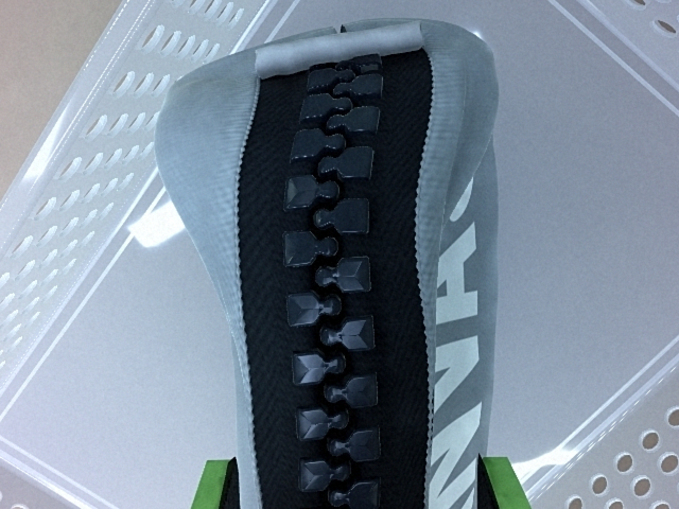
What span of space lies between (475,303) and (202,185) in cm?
9.7

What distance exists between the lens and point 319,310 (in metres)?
0.102

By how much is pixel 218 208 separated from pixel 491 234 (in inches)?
3.84

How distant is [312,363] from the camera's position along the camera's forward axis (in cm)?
10.3

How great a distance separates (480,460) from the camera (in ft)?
0.475

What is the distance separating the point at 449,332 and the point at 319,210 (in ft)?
0.265

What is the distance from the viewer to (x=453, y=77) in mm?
115

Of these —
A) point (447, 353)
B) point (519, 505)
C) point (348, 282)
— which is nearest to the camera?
point (348, 282)

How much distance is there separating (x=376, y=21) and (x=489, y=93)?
28 mm

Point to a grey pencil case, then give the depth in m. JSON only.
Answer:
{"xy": [345, 305], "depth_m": 0.104}

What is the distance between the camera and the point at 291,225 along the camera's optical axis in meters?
0.104

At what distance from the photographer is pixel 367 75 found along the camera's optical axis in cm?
11.4

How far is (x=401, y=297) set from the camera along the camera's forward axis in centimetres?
10.4

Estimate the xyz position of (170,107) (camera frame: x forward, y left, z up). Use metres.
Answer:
(0.118, 0.032, 0.028)

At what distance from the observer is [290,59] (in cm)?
11.5

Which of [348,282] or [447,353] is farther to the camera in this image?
[447,353]

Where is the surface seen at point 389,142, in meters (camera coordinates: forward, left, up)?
(0.107, -0.009, 0.019)

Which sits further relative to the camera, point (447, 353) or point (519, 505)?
point (447, 353)
